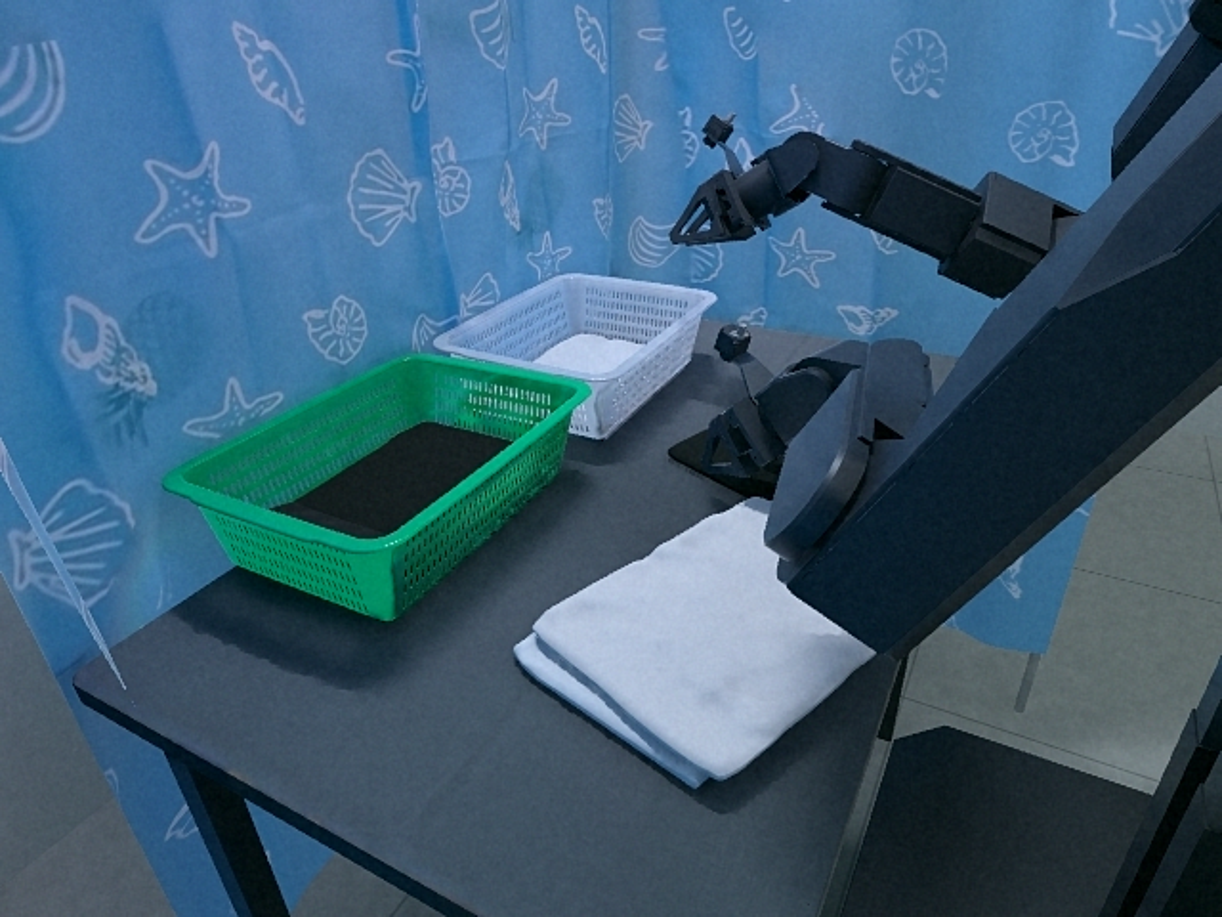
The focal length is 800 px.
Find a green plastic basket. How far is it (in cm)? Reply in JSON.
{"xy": [384, 604], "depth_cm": 67.1}
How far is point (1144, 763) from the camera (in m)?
1.418
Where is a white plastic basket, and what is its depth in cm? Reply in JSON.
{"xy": [598, 405], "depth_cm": 92.6}
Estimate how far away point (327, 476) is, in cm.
86.7
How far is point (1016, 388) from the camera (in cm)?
36.1
